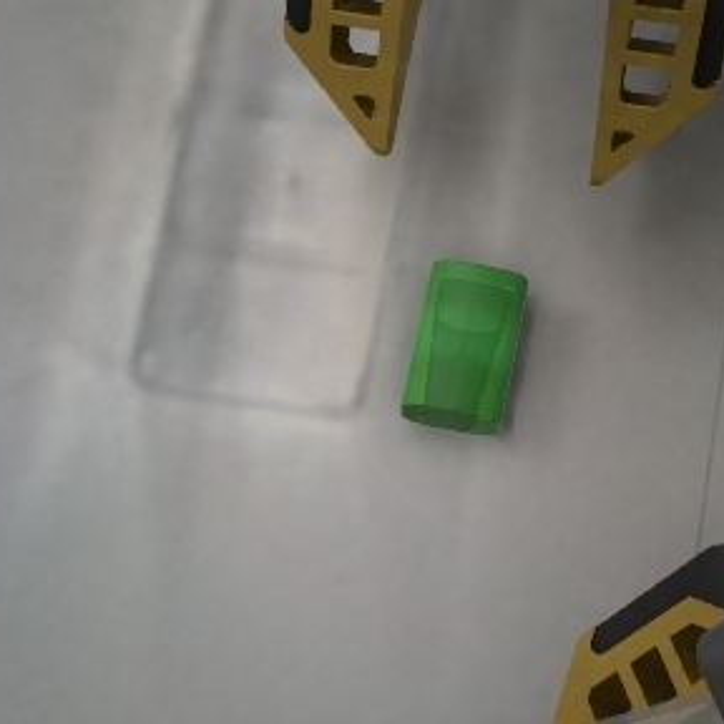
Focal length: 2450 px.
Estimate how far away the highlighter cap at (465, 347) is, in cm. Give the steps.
Real span ≈ 2.4 cm
Edge pixels: (415, 337), (515, 357)
Span in the image = sqrt((515 - 415)^2 + (357 - 337)^2) = 102 px
Distance from the camera = focal length * real span / span in the image = 2450 * 2.4 / 102 = 57.6 cm
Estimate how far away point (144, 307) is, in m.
0.595
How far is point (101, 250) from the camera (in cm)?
60.1
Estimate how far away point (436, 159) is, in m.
0.612
